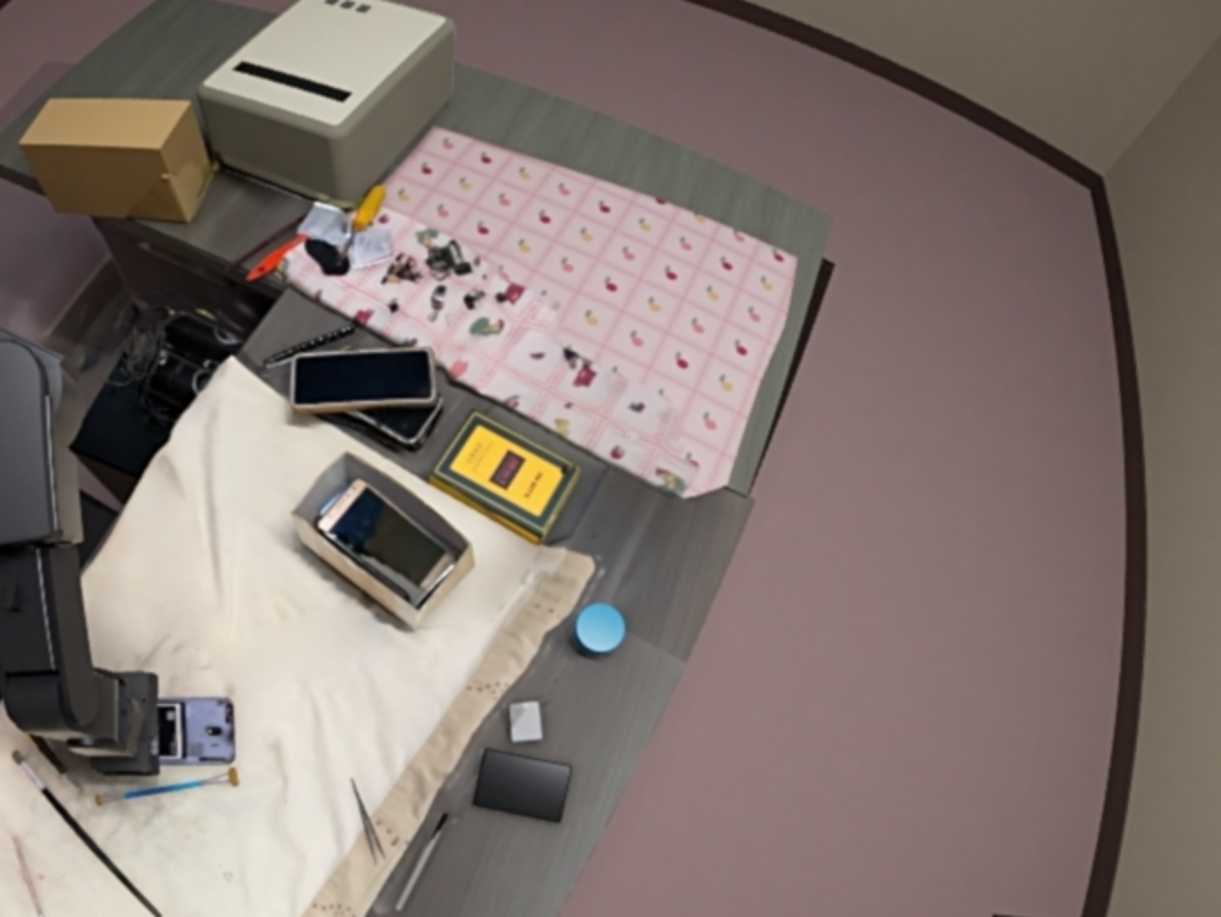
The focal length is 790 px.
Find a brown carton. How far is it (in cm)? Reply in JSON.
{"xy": [160, 178], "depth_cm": 97.8}
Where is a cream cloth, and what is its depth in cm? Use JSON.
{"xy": [294, 676], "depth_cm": 86.2}
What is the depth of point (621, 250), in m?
1.098
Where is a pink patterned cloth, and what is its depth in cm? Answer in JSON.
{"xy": [636, 342], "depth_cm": 104.2}
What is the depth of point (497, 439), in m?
0.945
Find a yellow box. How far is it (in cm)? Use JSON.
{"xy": [533, 483], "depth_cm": 92.7}
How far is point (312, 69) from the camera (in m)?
0.980
